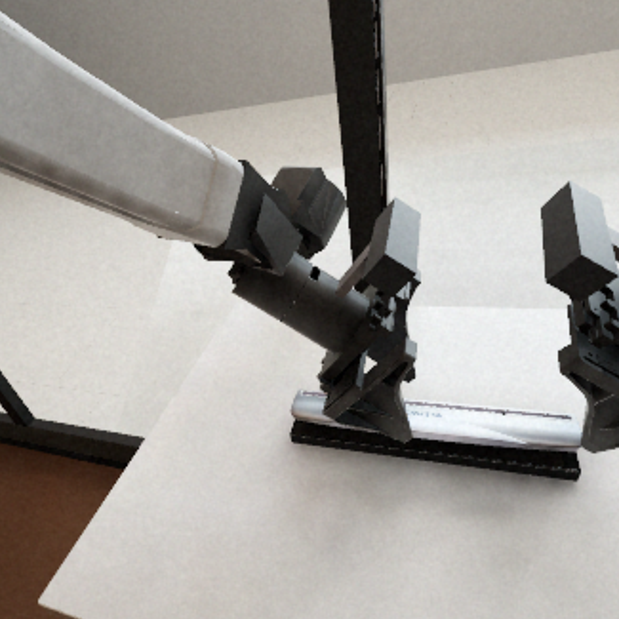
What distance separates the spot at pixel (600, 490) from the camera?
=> 0.401 m
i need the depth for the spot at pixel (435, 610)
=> 0.332 m
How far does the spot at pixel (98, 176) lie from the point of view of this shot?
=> 0.209 m
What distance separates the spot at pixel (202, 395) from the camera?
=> 0.543 m
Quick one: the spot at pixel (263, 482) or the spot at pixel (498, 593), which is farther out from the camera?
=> The spot at pixel (263, 482)
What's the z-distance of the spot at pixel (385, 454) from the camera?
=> 0.444 m
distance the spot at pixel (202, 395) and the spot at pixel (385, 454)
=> 0.233 m
